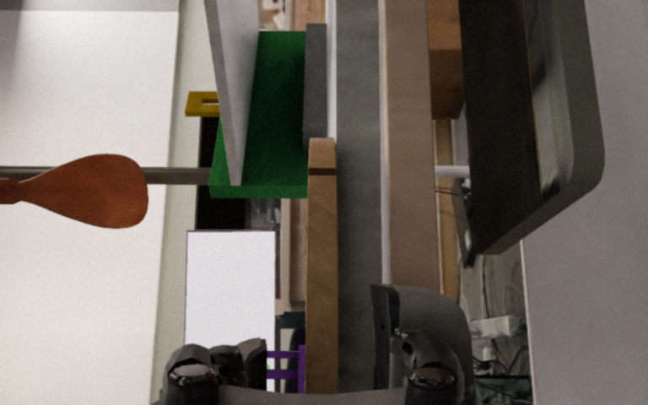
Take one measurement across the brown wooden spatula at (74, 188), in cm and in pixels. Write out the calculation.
True size ~ 6.4 cm
Opposite edges: (74, 159), (74, 220)
Size in the image = 220 - 159 = 61 px
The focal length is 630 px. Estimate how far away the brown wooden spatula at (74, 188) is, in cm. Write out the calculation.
Distance from the camera = focal length * true size / size in the image = 630 * 6.4 / 61 = 66.1 cm
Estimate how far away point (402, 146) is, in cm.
22.8
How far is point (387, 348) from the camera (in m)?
0.171
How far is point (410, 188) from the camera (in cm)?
22.4
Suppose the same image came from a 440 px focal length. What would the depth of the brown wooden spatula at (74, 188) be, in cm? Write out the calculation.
Distance from the camera = focal length * true size / size in the image = 440 * 6.4 / 61 = 46.2 cm
